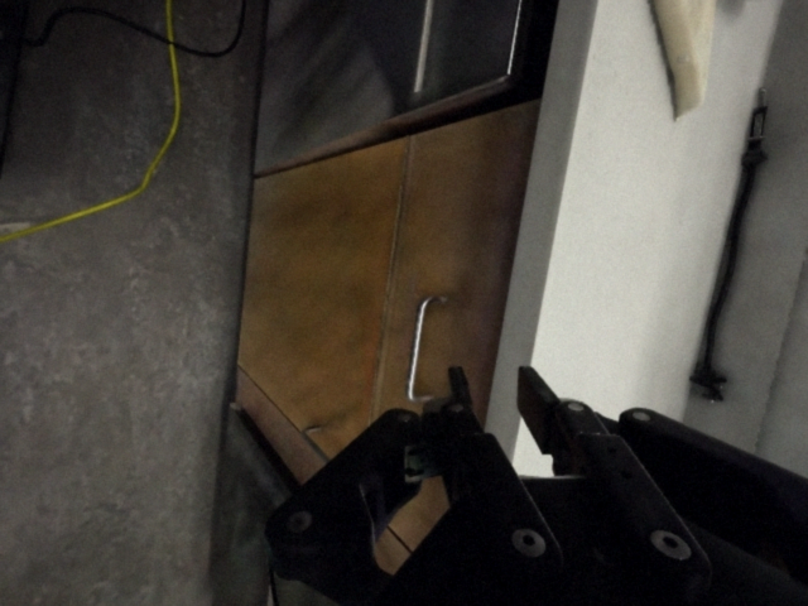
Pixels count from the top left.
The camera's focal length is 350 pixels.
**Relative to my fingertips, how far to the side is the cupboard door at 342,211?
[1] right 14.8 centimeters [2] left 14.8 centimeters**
[2] left 14.8 centimeters

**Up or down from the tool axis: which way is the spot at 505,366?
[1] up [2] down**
[2] down

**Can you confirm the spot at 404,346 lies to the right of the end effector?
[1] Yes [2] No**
[2] No

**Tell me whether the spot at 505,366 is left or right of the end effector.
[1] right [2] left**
[1] right

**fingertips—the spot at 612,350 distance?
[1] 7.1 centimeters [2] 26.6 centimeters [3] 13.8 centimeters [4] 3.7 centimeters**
[2] 26.6 centimeters

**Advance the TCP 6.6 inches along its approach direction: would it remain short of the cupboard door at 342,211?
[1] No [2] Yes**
[2] Yes

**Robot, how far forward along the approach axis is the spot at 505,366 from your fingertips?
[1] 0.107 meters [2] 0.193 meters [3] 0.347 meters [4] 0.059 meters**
[1] 0.107 meters

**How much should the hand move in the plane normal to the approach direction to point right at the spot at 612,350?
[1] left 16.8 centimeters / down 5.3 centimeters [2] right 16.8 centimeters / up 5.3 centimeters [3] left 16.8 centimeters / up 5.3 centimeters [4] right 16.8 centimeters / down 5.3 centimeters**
[4] right 16.8 centimeters / down 5.3 centimeters

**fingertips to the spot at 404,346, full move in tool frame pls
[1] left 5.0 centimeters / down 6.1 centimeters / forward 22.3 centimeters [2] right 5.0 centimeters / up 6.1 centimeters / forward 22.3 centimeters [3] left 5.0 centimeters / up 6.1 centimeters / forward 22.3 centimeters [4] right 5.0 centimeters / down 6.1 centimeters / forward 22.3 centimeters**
[1] left 5.0 centimeters / down 6.1 centimeters / forward 22.3 centimeters

